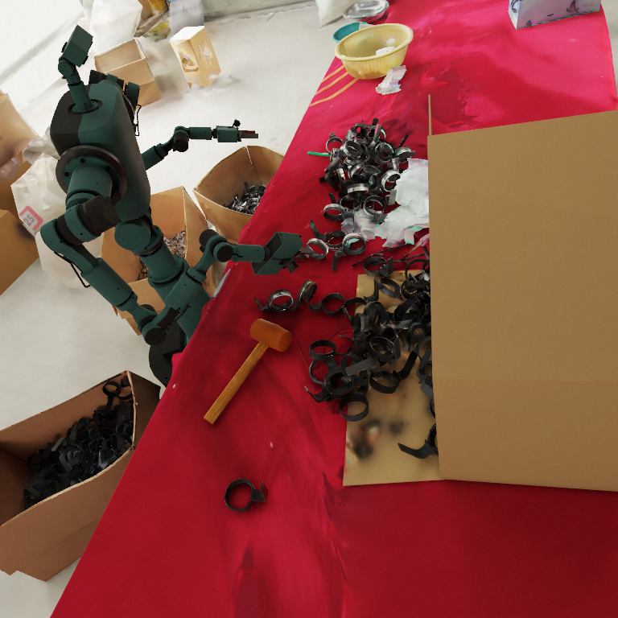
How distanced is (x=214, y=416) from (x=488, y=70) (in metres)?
1.81

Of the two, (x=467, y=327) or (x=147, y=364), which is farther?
(x=147, y=364)

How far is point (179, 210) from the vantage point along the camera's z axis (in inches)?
106.50

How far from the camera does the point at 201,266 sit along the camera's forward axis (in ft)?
3.88

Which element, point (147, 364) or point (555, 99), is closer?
point (555, 99)

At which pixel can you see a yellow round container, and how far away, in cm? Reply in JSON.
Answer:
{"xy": [360, 54], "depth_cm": 226.8}

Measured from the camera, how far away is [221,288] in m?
1.49

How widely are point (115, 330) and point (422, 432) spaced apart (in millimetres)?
2047

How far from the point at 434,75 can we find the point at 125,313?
1.85 meters

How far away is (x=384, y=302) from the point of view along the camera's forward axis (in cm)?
128.5

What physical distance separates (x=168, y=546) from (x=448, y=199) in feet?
3.12

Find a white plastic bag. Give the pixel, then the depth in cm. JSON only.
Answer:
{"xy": [398, 224], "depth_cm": 143.4}

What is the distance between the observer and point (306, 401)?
115.2cm

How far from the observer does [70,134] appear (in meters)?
1.11

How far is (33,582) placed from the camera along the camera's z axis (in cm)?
176.9

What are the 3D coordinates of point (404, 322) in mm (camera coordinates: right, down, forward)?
(242, 34, 1153)

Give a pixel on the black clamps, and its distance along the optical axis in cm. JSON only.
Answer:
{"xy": [408, 316], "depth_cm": 120.7}

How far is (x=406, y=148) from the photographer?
161.1 centimetres

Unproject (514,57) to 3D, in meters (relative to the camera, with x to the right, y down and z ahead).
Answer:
(0.884, -1.081, 1.951)

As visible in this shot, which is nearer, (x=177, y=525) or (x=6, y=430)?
(x=177, y=525)
